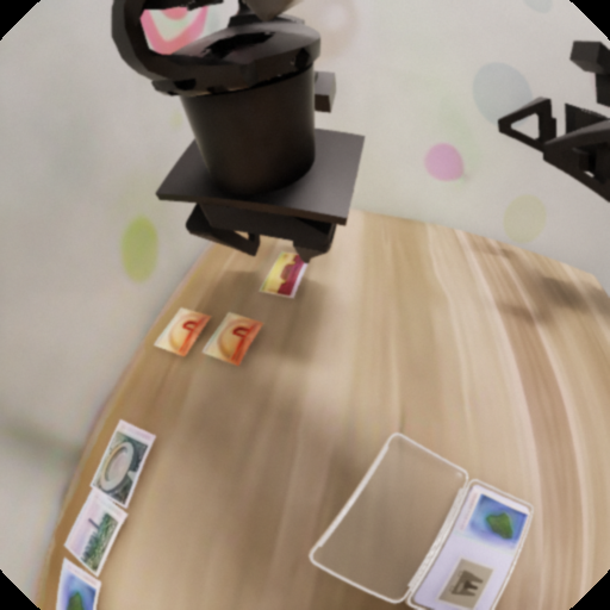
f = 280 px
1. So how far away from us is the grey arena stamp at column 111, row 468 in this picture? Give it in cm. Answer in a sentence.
The grey arena stamp at column 111, row 468 sits about 11.7 cm away.
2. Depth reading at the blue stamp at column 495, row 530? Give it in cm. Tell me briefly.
Looks like 9.2 cm.
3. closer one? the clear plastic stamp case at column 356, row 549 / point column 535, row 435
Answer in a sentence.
That's the clear plastic stamp case at column 356, row 549.
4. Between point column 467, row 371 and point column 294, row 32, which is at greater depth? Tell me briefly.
Point column 467, row 371, by depth.
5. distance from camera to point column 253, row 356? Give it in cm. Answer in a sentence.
The camera is 18.4 cm from point column 253, row 356.
